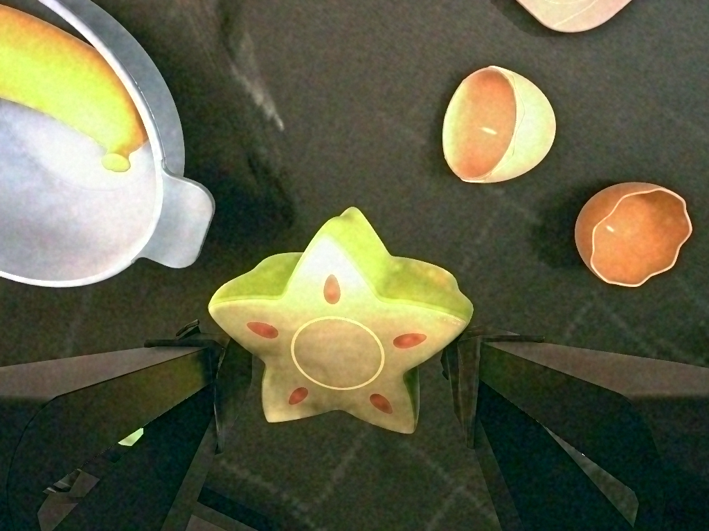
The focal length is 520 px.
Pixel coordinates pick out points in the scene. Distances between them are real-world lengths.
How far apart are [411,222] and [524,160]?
7.0 cm

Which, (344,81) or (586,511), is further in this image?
(344,81)

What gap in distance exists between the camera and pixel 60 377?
65 mm

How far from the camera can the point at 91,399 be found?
0.061m

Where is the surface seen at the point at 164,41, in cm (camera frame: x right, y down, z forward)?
(-8.0, -9.4, 21.8)

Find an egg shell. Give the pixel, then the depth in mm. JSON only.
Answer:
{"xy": [508, 112], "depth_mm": 215}

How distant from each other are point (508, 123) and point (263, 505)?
0.988 ft

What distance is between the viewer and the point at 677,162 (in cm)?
22.1

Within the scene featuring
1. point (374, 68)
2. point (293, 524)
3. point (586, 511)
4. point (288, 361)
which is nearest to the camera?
point (586, 511)

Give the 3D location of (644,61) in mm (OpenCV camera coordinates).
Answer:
(114, -80, 203)

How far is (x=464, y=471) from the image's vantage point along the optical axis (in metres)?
0.327

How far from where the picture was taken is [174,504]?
87mm

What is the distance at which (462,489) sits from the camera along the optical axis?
336 mm

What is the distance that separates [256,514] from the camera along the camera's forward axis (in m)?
0.372

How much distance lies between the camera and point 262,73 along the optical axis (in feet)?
0.723

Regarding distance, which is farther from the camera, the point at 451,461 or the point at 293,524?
the point at 293,524

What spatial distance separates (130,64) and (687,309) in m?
0.267

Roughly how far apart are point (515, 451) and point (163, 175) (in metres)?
0.152
